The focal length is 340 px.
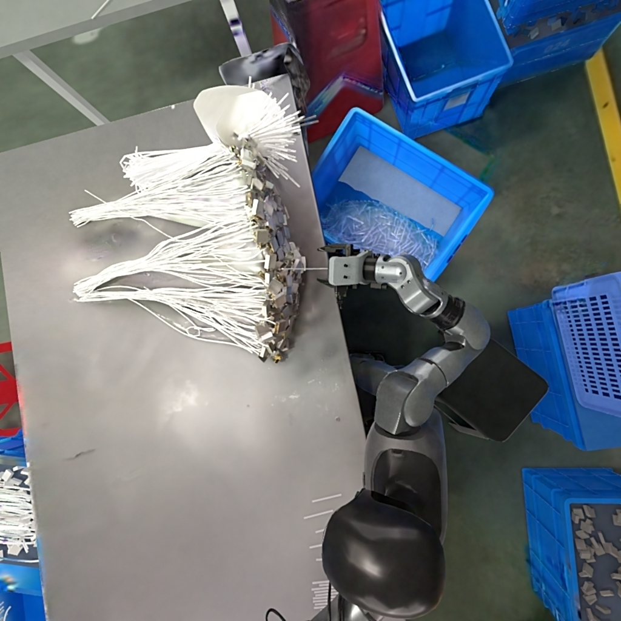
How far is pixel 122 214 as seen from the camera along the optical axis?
100.9 cm

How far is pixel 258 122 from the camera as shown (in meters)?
0.784

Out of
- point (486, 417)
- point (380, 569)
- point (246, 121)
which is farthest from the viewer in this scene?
point (486, 417)

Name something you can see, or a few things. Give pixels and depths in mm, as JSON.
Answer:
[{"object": "blue plastic crate", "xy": [390, 142], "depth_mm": 1159}]

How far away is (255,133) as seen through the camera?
785mm

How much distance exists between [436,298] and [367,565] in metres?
0.389

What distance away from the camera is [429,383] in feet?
1.836

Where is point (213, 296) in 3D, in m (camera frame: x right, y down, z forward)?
(-0.255, -0.038, 0.896)

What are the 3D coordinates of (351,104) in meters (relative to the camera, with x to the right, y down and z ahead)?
(0.193, -0.973, 1.603)

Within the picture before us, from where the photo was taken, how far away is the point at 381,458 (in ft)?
1.827

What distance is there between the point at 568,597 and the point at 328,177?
172.5 cm

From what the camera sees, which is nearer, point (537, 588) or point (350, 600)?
point (350, 600)

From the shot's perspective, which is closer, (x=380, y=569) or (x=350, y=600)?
(x=380, y=569)

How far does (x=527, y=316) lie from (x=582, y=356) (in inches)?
11.94

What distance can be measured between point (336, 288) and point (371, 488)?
1.127ft

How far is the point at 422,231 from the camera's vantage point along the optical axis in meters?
1.301

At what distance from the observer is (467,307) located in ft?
1.966

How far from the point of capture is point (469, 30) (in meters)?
1.533
